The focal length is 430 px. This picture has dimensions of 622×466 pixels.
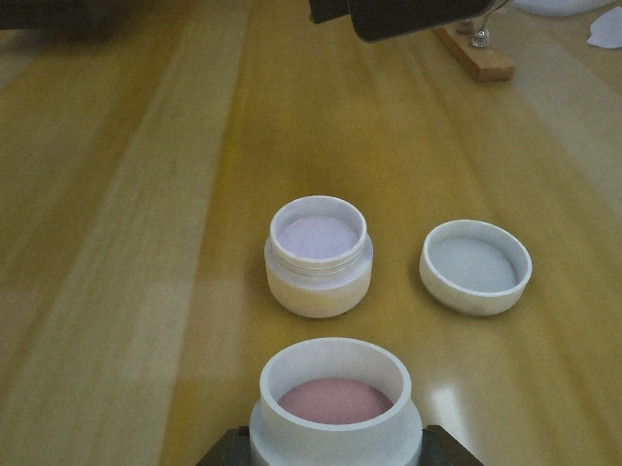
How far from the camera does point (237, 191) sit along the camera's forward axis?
0.182 m

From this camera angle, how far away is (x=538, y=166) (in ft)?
0.620

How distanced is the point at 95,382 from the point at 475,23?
0.325 metres

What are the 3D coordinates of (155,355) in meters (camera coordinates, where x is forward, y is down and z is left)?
(0.127, 0.036, 0.046)

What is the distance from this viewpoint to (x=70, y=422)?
114 mm

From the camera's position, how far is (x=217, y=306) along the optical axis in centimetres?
14.0

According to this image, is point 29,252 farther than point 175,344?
Yes

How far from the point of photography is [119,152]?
20.5 cm

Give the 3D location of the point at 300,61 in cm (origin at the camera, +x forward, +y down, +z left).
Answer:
(27.4, -10.8, 0.6)

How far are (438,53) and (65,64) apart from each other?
23.9 centimetres

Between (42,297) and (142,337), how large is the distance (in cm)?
4.1

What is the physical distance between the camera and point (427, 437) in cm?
8.1

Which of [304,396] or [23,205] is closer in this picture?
[304,396]

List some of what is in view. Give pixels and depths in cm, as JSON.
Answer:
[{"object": "wooden nail tip stand", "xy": [468, 56], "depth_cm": 25.1}, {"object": "open white gel pot", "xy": [302, 235], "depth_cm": 13.8}, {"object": "white lid", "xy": [462, 253], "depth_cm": 14.8}]

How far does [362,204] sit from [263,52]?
0.533 feet

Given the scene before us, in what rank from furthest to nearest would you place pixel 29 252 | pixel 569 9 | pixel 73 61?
1. pixel 569 9
2. pixel 73 61
3. pixel 29 252

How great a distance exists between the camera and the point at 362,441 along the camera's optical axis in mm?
71

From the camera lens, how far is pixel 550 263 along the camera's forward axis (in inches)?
5.87
